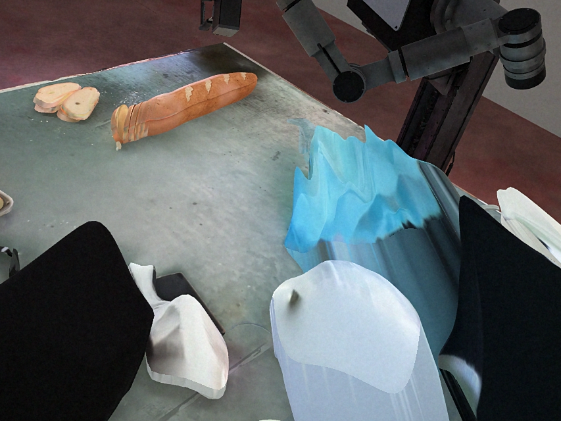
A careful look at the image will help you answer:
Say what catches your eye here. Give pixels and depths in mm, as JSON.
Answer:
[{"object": "long bread loaf", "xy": [171, 104], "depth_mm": 1469}, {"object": "crumpled white wrap", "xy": [172, 357], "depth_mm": 941}]

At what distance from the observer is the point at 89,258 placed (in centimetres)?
95.2

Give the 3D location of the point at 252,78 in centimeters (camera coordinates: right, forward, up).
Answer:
(-7.6, 169.8, 35.2)

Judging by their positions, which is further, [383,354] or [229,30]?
[229,30]

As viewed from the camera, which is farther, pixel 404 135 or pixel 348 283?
pixel 404 135

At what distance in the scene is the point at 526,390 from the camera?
929 millimetres

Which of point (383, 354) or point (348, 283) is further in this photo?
point (348, 283)

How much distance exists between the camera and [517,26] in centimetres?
113.3

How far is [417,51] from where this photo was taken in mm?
1166

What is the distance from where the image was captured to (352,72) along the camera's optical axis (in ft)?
3.845

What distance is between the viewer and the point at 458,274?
3.706 ft

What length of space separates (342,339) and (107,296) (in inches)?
13.84

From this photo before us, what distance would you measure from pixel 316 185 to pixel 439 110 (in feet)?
1.926

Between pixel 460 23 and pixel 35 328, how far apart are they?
982 mm

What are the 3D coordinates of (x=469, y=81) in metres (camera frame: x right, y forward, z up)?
(0.479, 1.614, 0.327)

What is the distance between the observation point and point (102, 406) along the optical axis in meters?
0.842

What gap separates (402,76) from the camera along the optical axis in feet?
3.899

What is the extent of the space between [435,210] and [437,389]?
13.91 inches
